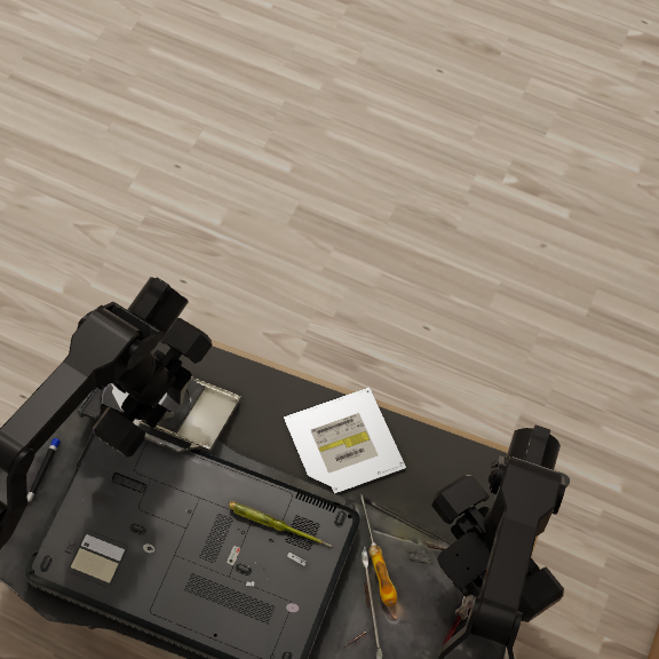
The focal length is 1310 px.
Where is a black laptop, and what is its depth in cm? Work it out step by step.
Position in the image: (133, 558)
Endpoints: (61, 499), (329, 602)
Span in pixels = √((329 - 61)² + (602 - 499)²) = 287 px
Physical span ≈ 37.7 cm
Distance = focal length × physical span / span in pixels = 1310 × 37.7 / 287 = 172.1 cm
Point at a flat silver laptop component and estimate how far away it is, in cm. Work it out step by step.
Position in the image: (355, 449)
Endpoints: (300, 458), (387, 427)
Span in pixels = √((387 - 300)² + (458 - 427)²) = 92 px
Physical span ≈ 13.0 cm
Distance = focal length × physical span / span in pixels = 1310 × 13.0 / 92 = 185.1 cm
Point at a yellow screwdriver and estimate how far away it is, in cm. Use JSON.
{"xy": [390, 597], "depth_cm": 169.1}
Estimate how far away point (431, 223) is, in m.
2.32
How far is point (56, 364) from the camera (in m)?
2.17
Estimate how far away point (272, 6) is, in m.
2.54
